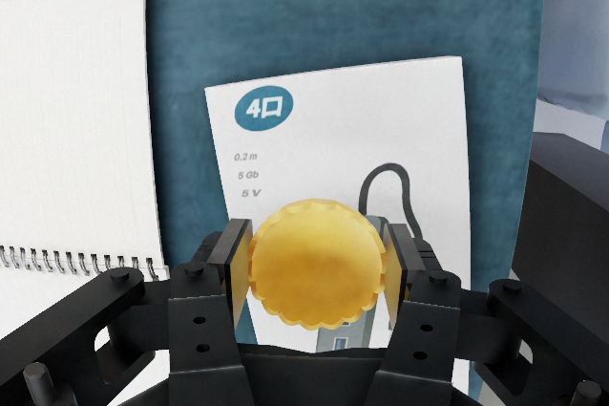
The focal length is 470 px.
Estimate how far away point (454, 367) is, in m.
0.230
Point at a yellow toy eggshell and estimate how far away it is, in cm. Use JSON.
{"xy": [296, 271], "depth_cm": 16.5}
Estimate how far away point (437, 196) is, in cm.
20.3
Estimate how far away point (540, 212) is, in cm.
46.7
